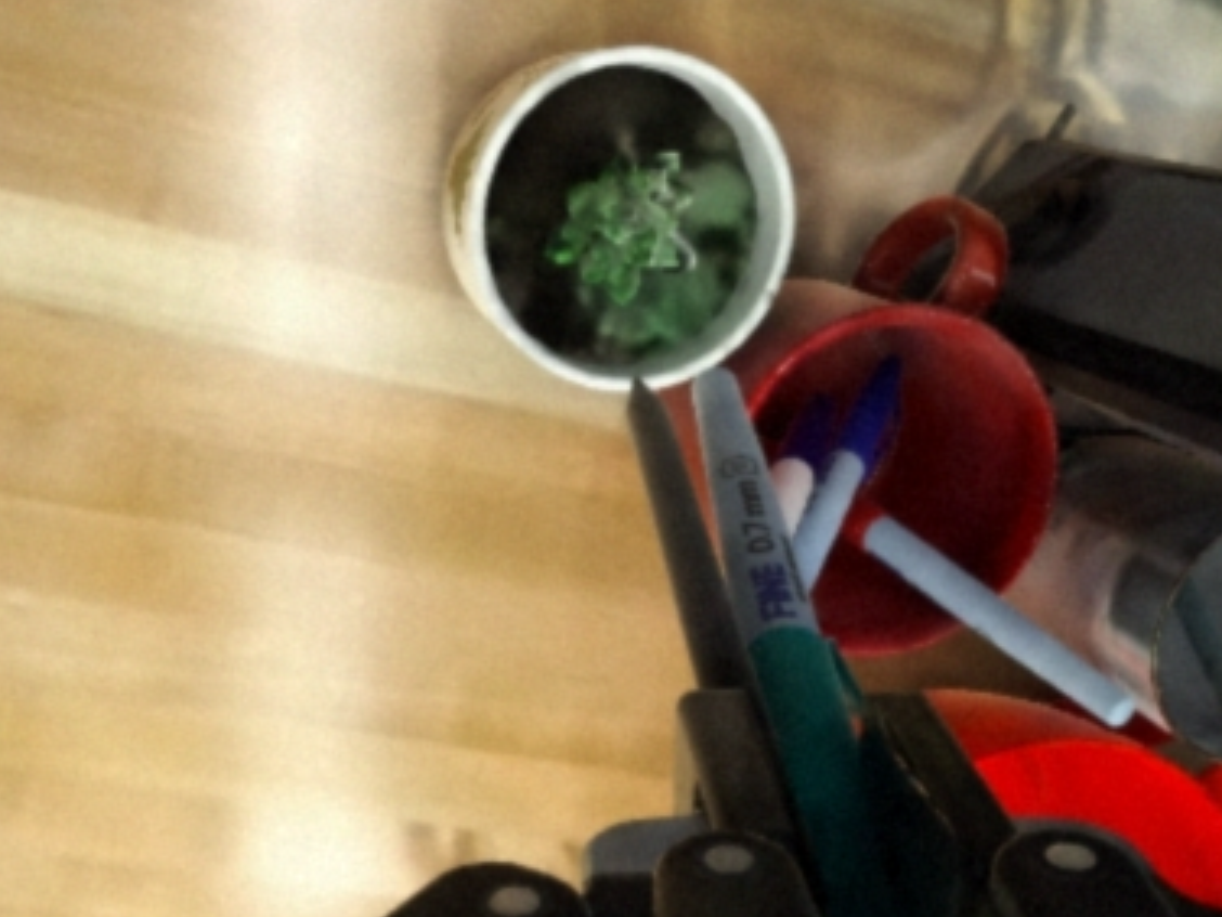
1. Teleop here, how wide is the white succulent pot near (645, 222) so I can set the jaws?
3.5 inches
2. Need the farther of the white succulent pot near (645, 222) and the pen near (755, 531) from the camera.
The white succulent pot
